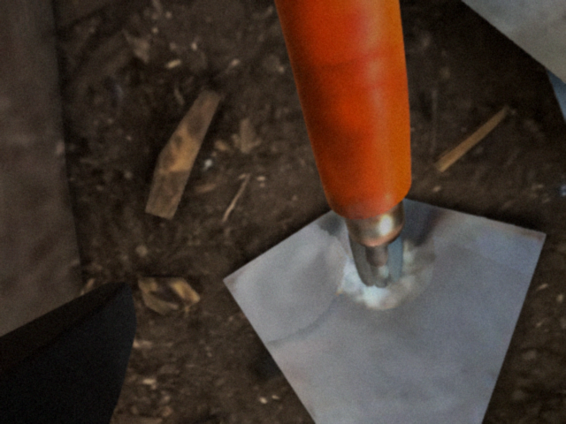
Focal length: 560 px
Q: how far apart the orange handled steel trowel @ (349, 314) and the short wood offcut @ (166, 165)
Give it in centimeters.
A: 9.9 cm.
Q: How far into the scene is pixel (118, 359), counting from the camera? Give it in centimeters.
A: 10.0 cm.
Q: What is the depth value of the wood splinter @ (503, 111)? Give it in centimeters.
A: 20.3 cm.
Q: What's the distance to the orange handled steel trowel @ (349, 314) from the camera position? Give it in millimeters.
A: 239 mm.
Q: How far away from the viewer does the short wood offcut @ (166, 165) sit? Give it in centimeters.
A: 21.2 cm.
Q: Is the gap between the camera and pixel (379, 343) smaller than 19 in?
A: Yes.
